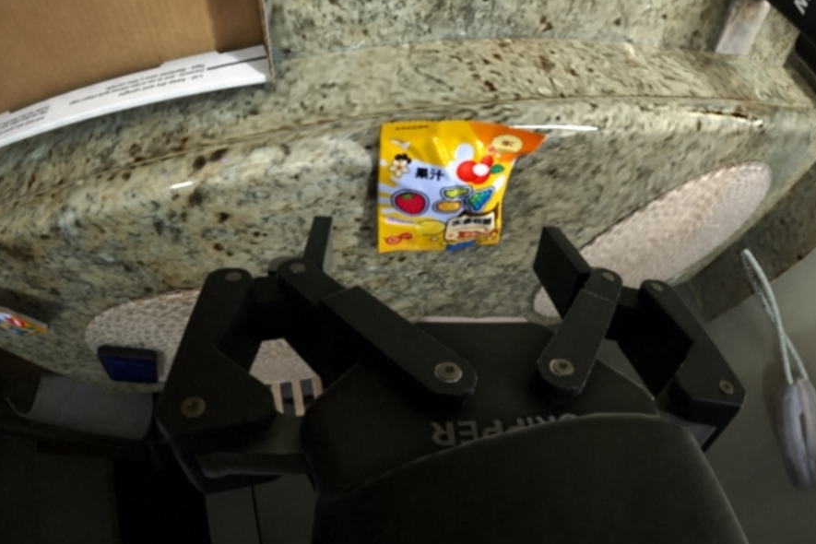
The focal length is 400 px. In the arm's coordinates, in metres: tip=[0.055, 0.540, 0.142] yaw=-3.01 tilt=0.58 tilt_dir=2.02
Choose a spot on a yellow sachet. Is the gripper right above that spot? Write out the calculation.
Yellow sachet: at (462, 199)
Where the gripper would land: (406, 139)
Gap right in the picture ≈ 0.033 m
Gap up in the picture ≈ -0.037 m
Picture right, in the arm's axes = (cos(yaw), sin(yaw)) = (cos(-3.01), sin(-3.01)) = (-0.991, -0.131)
Picture up, in the arm's axes = (-sin(yaw), cos(yaw)) = (0.131, -0.991)
Move = gap right × picture right + gap up × picture up = 0.033 × (-0.991, -0.131) + (-0.037) × (0.131, -0.991) = (-0.038, 0.032) m
New position = tip + move = (0.055, 0.540) + (-0.038, 0.032) = (0.017, 0.572) m
Distance to move = √((-0.038)² + 0.032²) = 0.050 m
Lined up (within 0.02 m)? 0.050 ≥ 0.02, so no
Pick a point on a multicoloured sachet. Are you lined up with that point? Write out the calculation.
Multicoloured sachet: at (9, 318)
Where the gripper would land: (406, 139)
Gap right in the picture ≈ -0.345 m
Gap up in the picture ≈ -0.113 m
Picture right, in the arm's axes = (cos(yaw), sin(yaw)) = (cos(-3.01), sin(-3.01)) = (-0.991, -0.131)
Picture up, in the arm's axes = (-sin(yaw), cos(yaw)) = (0.131, -0.991)
Move = gap right × picture right + gap up × picture up = -0.345 × (-0.991, -0.131) + (-0.113) × (0.131, -0.991) = (0.327, 0.157) m
New position = tip + move = (0.055, 0.540) + (0.327, 0.157) = (0.382, 0.697) m
Distance to move = √(0.327² + 0.157²) = 0.363 m
Lined up (within 0.02 m)? 0.363 ≥ 0.02, so no
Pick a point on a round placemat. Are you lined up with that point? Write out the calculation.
Round placemat: at (719, 193)
Where the gripper would land: (406, 139)
Gap right in the picture ≈ 0.378 m
Gap up in the picture ≈ -0.099 m
Picture right, in the arm's axes = (cos(yaw), sin(yaw)) = (cos(-3.01), sin(-3.01)) = (-0.991, -0.131)
Picture up, in the arm's axes = (-sin(yaw), cos(yaw)) = (0.131, -0.991)
Move = gap right × picture right + gap up × picture up = 0.378 × (-0.991, -0.131) + (-0.099) × (0.131, -0.991) = (-0.388, 0.049) m
New position = tip + move = (0.055, 0.540) + (-0.388, 0.049) = (-0.333, 0.589) m
Distance to move = √((-0.388)² + 0.049²) = 0.391 m
Lined up (within 0.02 m)? 0.391 ≥ 0.02, so no
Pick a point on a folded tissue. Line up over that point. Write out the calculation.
Folded tissue: at (734, 41)
Where the gripper would land: (406, 139)
Gap right in the picture ≈ 0.405 m
Gap up in the picture ≈ 0.031 m
Picture right, in the arm's axes = (cos(yaw), sin(yaw)) = (cos(-3.01), sin(-3.01)) = (-0.991, -0.131)
Picture up, in the arm's axes = (-sin(yaw), cos(yaw)) = (0.131, -0.991)
Move = gap right × picture right + gap up × picture up = 0.405 × (-0.991, -0.131) + 0.031 × (0.131, -0.991) = (-0.397, -0.084) m
New position = tip + move = (0.055, 0.540) + (-0.397, -0.084) = (-0.342, 0.456) m
Distance to move = √((-0.397)² + (-0.084)²) = 0.406 m
Lined up already (within 0.02 m)? 0.406 ≥ 0.02, so no
